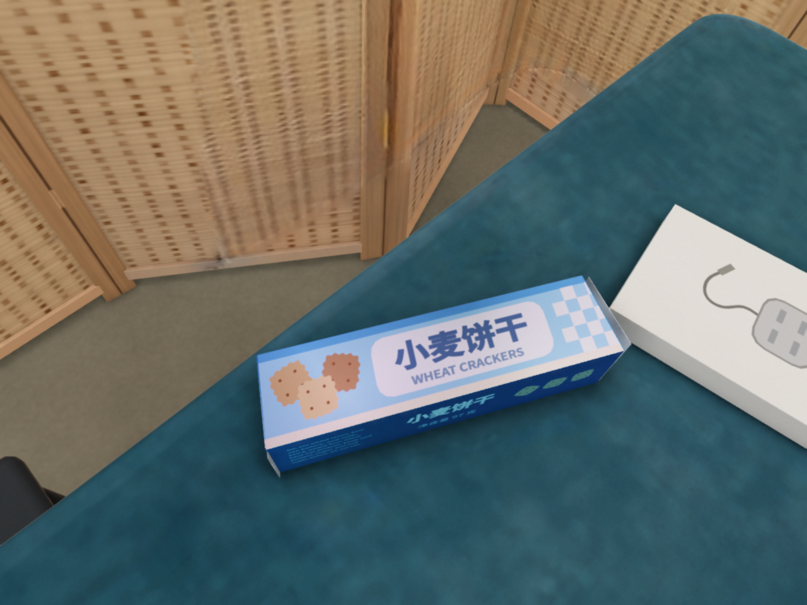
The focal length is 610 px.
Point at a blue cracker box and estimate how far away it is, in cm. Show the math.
Position in the image: (556, 329)
Edge pixels: (262, 418), (612, 313)
Apparent size = √((612 - 262)² + (418 - 313)²) = 365 px
True size ≈ 21.2 cm
Depth = focal length · true size / apparent size = 610 · 21.2 / 365 = 35.4 cm
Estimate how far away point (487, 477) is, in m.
0.36
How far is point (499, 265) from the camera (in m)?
0.44
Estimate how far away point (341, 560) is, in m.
0.34
